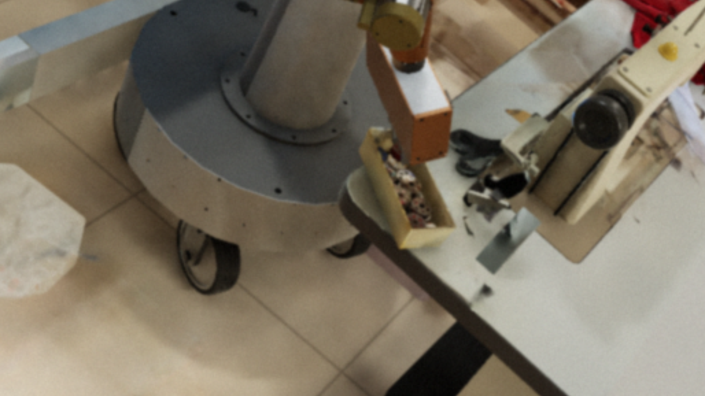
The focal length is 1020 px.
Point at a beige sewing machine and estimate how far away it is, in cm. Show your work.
Location: (627, 166)
Opposite edges: (581, 87), (666, 164)
Size in the image = sqrt((666 - 581)**2 + (164 - 87)**2) = 115 px
Real size ~ 17.6 cm
Distance from the camera = focal length * real size / size in the image = 1020 * 17.6 / 115 = 156.1 cm
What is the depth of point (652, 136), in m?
1.576
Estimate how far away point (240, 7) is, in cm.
199.6
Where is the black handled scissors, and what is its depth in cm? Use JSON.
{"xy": [471, 154], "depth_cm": 133.1}
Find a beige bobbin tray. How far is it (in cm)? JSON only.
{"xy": [399, 233], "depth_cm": 116.8}
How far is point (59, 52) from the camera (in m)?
1.786
